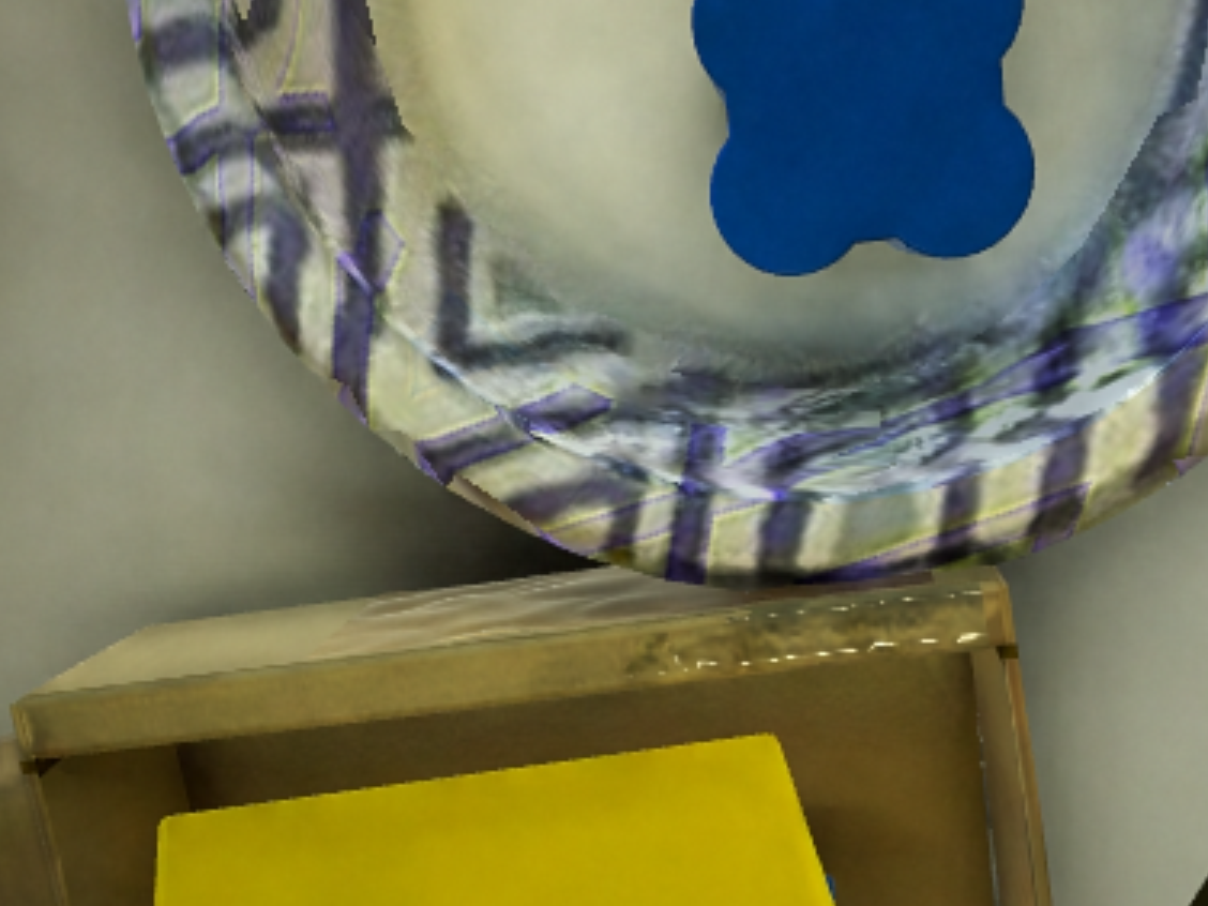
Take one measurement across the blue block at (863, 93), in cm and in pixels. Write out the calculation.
True size ≈ 3.0 cm
Opposite edges: (726, 108), (1002, 78)
Size in the image = √((1002 − 726)² + (108 − 78)²) = 278 px
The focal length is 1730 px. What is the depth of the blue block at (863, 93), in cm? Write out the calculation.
Distance = focal length × true size / size in the image = 1730 × 3.0 / 278 = 18.7 cm
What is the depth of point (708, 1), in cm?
18.6
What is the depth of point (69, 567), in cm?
25.1
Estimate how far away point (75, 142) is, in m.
0.236
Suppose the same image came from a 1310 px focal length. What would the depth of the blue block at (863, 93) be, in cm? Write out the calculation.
Distance = focal length × true size / size in the image = 1310 × 3.0 / 278 = 14.1 cm
